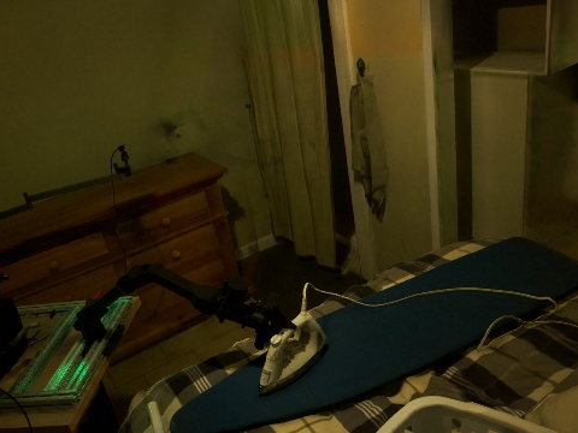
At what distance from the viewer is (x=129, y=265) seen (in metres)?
2.617

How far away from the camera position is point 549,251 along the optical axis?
1.715 meters

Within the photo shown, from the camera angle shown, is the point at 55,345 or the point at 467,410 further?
the point at 55,345

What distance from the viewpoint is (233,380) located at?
1426mm

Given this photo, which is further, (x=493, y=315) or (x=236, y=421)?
(x=493, y=315)

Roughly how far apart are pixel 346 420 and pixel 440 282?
608mm

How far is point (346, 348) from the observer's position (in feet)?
4.813

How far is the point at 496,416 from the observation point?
95.0cm

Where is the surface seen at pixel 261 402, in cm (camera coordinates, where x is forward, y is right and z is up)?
(133.6, -7.2, -49.1)

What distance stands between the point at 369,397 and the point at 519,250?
0.777m

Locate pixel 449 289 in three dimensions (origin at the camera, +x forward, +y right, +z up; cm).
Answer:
(162.2, 51.0, -23.2)

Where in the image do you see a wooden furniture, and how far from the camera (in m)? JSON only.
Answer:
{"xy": [176, 217], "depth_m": 2.682}

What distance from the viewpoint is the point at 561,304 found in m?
1.524

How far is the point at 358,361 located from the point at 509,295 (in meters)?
0.524

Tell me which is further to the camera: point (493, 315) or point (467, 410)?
point (493, 315)

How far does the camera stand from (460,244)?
6.320ft

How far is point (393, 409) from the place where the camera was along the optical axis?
126.4cm

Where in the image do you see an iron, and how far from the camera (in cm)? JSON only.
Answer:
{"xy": [282, 363], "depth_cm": 136.9}

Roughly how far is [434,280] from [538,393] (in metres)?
0.499

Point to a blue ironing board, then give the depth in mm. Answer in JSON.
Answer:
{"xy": [449, 327], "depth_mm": 1469}
